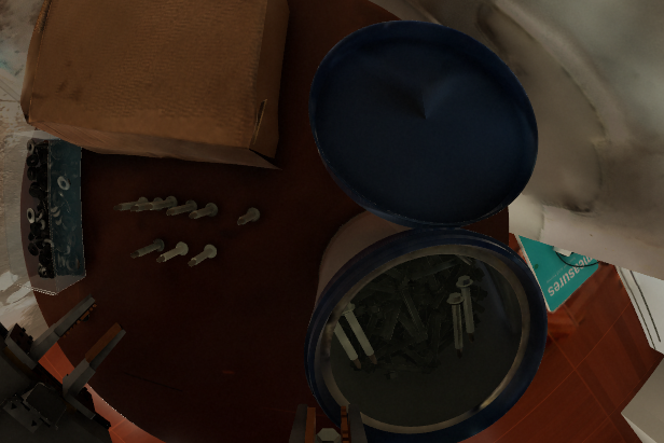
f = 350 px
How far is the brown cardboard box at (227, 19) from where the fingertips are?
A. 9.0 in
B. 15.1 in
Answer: A. 9.0 in
